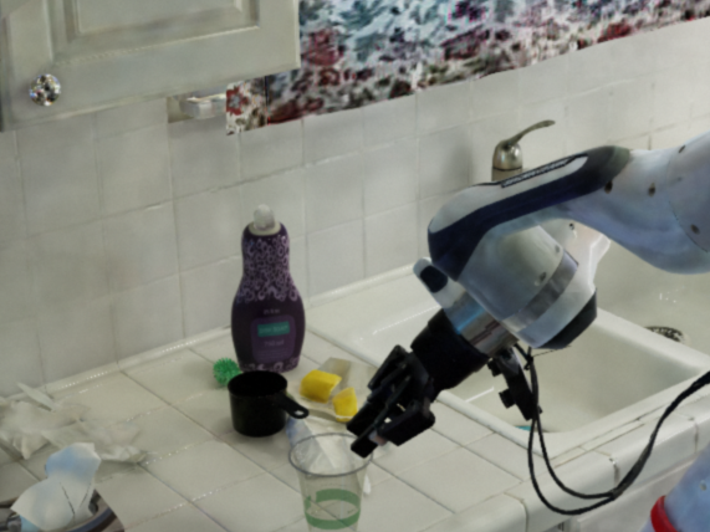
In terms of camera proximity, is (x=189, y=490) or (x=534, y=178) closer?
(x=534, y=178)

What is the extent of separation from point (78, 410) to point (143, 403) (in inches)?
3.78

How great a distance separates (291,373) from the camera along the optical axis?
207.5 centimetres

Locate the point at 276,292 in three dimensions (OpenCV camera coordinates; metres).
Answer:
(-0.106, 0.036, 2.028)

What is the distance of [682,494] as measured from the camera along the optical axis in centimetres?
118.0

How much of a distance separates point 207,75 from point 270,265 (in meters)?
0.407

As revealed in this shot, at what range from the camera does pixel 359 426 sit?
163.5 centimetres

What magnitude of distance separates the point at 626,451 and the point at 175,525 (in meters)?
0.566

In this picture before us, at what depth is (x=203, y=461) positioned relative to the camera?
1858mm

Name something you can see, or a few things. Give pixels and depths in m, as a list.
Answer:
- purple soap bottle [275,293]: 2.028 m
- crumpled white tissues [117,441]: 1.902 m
- clear cup [340,510]: 1.641 m

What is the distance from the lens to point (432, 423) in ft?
5.057

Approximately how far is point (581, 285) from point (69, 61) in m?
0.580

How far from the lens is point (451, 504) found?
5.757 ft

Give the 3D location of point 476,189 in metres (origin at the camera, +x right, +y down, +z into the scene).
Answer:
(0.117, -0.074, 1.425)

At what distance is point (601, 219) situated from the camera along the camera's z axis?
4.210 feet

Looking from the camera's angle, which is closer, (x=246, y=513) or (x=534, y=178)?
(x=534, y=178)

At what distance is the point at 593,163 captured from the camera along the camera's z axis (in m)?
1.287
